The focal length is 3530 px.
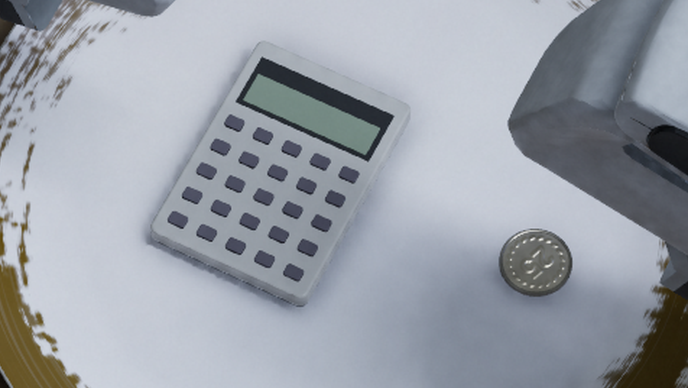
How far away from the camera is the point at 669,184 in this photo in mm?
1015

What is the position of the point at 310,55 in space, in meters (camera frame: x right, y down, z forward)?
(-0.012, -0.047, 1.202)

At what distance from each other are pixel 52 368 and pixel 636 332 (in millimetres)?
190

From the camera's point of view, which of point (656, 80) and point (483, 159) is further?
point (483, 159)

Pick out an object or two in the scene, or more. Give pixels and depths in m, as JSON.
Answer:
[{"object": "light grey calculator", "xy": [273, 209], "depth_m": 1.165}, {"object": "silver coin", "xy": [534, 265], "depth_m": 1.163}]

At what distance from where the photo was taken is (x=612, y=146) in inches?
39.83

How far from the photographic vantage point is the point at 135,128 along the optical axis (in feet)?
3.899

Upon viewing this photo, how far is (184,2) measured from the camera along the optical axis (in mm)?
1209

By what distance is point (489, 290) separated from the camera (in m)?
1.162

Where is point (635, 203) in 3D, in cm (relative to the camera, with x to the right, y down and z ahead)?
(8.5, 0.3, 103.4)

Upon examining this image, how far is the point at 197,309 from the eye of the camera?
115.8 centimetres

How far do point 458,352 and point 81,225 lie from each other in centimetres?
13.3

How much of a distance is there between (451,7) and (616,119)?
0.817 ft

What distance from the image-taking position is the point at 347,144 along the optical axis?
117.5 cm

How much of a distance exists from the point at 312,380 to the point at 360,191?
0.218 ft

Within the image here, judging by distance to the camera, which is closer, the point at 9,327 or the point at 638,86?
the point at 638,86

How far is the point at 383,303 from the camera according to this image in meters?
1.159
